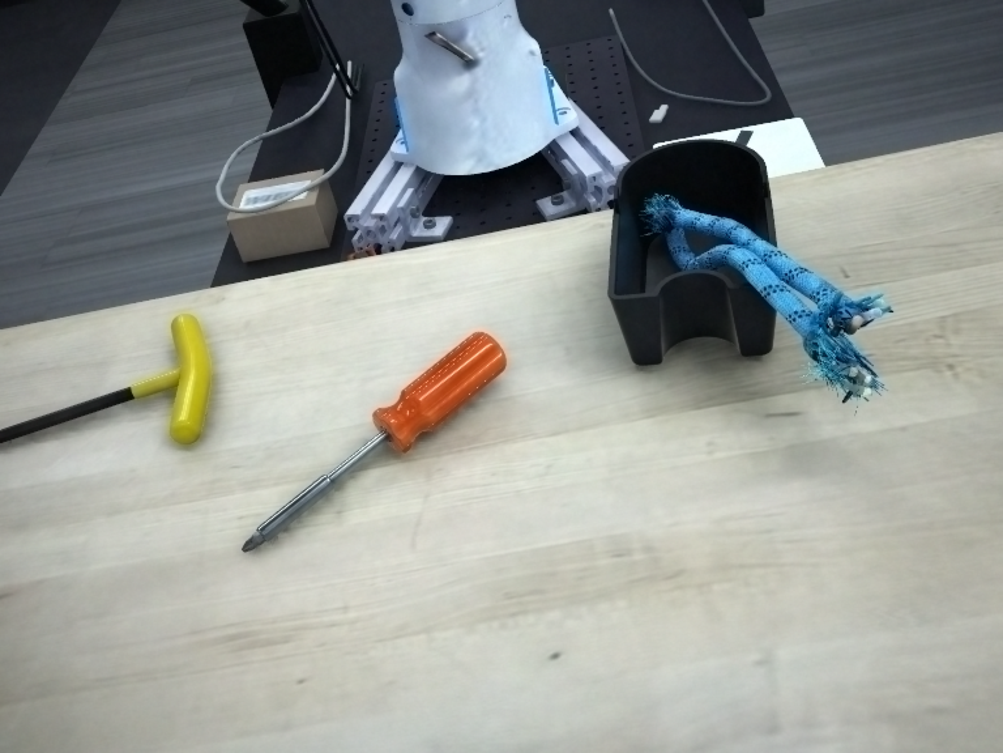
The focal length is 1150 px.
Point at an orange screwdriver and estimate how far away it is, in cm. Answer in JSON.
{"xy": [444, 386], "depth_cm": 66.5}
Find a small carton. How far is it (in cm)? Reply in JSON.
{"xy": [307, 213], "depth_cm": 112.1}
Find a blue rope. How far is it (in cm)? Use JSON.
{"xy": [790, 307], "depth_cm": 58.7}
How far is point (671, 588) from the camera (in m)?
0.552
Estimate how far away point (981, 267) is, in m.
0.695
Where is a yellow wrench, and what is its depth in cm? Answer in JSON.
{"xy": [184, 429], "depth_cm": 70.7}
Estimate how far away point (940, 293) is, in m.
0.684
